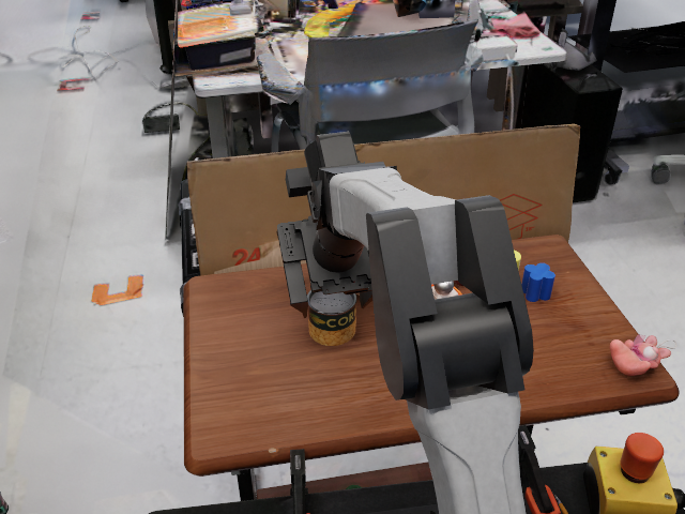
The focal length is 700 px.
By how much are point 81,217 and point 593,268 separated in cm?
180.5

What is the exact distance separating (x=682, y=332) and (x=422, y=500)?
154.3 cm

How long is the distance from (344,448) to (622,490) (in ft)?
0.985

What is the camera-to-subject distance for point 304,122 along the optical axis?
1.894 metres

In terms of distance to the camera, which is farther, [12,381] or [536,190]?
[12,381]

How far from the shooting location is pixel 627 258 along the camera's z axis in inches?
91.81

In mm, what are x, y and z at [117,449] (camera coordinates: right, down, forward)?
(-553, 472, 1717)

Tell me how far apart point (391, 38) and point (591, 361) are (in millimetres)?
1130

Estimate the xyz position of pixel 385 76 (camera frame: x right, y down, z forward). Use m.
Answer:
(0.115, -0.477, 1.848)

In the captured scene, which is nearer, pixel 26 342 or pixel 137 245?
pixel 26 342

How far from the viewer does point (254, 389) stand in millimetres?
863

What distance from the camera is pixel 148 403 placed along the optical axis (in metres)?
1.836

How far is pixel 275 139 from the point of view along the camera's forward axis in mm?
2386

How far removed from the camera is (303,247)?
83.8 centimetres

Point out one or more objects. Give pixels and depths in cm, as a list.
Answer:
- corn can (328,333): 90.8 cm
- blue block (532,288): 97.9 cm

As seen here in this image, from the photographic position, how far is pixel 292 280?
836 millimetres

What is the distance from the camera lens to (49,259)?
2352 millimetres

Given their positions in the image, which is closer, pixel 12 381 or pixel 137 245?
pixel 12 381
